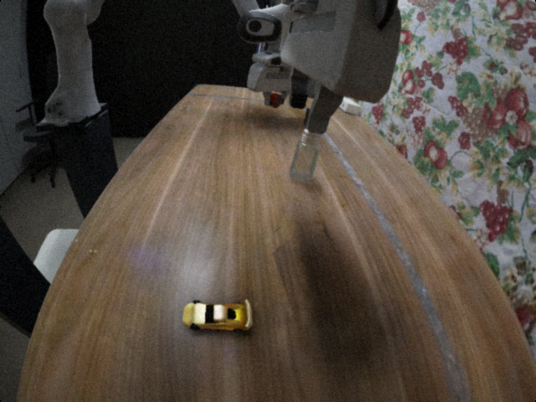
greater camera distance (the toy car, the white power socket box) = the white power socket box
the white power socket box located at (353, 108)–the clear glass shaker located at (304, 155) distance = 69.9 centimeters
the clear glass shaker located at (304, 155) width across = 4.0 centimeters
